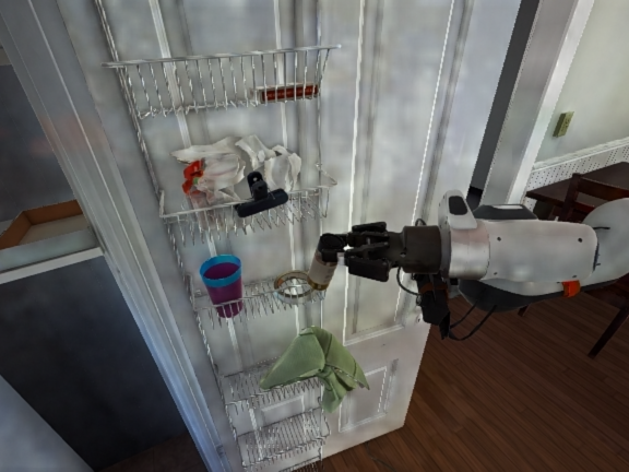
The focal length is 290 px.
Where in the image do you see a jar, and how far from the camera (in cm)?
(318, 270), 50.2 cm

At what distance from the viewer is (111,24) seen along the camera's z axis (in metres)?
0.365

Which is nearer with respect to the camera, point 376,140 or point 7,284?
point 376,140

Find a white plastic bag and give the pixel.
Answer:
(214, 185)

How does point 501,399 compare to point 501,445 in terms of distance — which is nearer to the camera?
point 501,445

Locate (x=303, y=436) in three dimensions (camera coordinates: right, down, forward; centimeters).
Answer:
(-5.4, 77.1, 111.7)

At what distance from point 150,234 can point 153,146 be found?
0.166 meters

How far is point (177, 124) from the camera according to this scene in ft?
1.485

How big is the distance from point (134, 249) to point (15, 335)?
0.627m

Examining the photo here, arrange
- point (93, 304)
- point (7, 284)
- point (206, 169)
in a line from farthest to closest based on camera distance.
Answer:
point (93, 304) > point (7, 284) > point (206, 169)

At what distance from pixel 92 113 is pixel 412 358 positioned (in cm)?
118.2

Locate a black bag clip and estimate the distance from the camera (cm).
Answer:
(261, 197), 43.2 cm

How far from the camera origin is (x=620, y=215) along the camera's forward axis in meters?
0.534

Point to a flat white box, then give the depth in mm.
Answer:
(47,225), 609 mm

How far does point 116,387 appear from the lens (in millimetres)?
1036

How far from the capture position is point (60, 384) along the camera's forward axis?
91.6 cm

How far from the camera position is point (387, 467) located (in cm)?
128.2

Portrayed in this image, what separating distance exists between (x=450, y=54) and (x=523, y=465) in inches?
63.35

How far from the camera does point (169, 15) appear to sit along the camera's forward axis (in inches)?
15.47

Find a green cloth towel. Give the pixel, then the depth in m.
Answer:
(309,351), 0.695 m

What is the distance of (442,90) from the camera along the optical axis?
0.626 meters

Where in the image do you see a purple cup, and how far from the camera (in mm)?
[214, 275], 571 mm

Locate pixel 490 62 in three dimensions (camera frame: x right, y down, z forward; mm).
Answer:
(346, -347, 628)
